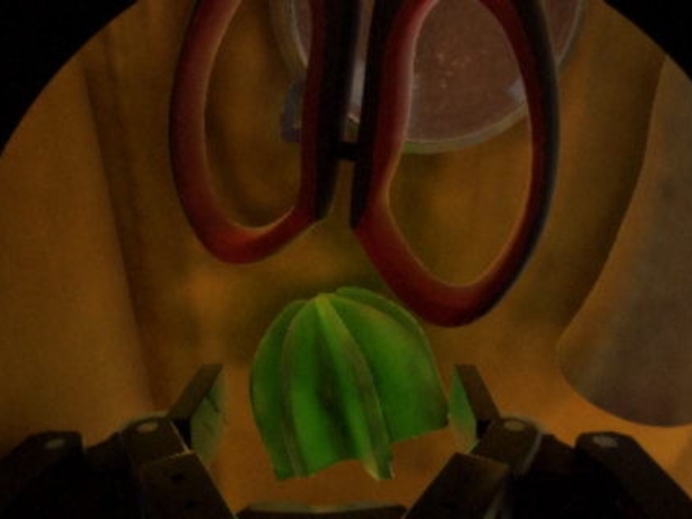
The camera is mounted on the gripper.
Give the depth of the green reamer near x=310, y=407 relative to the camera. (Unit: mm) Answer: It's 163 millimetres away.
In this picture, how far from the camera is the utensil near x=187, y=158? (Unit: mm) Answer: 146 millimetres, roughly.
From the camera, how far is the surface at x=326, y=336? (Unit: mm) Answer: 170 millimetres or so.
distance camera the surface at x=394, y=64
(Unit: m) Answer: Looks like 0.116 metres.
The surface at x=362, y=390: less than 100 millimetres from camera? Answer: no
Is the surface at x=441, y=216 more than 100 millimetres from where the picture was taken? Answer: yes
